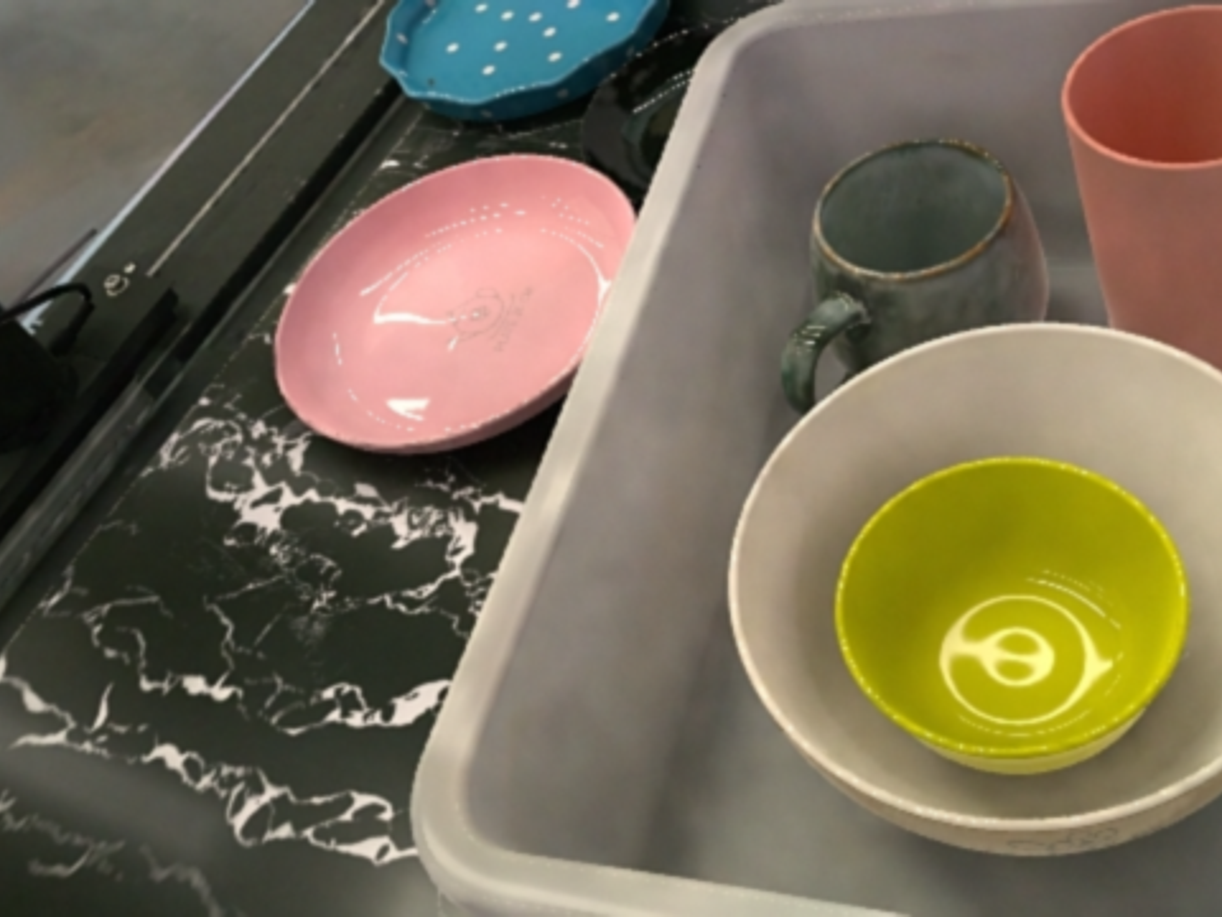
(1) Would you mind estimating how wide the green bowl at (x=1019, y=615) is in millimetres? Format: JSON
Solution: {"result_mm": 114}
(2) Depth check: which is nearer the camera, the green bowl at (x=1019, y=615) or the pink plate at (x=530, y=278)? Format: JSON
Solution: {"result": "green bowl"}
